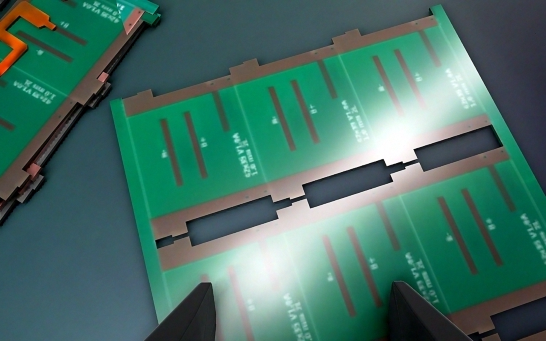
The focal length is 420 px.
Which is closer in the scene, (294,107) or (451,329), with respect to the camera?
(451,329)

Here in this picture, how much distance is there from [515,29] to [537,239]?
71 millimetres

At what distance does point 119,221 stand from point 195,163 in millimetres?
28

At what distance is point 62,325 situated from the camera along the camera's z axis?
4.53 inches

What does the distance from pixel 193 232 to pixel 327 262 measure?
0.039 metres

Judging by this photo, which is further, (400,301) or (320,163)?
(320,163)

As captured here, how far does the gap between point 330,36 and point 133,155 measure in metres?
0.076

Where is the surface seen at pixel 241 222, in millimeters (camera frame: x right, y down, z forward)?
(-9, 15, 123)

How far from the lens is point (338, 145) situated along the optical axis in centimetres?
12.7

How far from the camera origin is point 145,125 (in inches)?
5.15

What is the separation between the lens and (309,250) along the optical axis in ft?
0.386

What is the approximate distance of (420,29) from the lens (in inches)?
5.48

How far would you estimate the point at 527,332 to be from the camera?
11.1 cm

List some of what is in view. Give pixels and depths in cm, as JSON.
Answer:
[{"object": "green circuit board panel", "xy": [198, 150], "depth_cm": 12.8}]

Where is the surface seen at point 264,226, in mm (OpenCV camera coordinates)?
(-2, 16, 120)

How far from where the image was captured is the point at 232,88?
0.134 meters

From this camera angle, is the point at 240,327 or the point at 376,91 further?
the point at 376,91

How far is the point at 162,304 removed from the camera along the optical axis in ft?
0.374
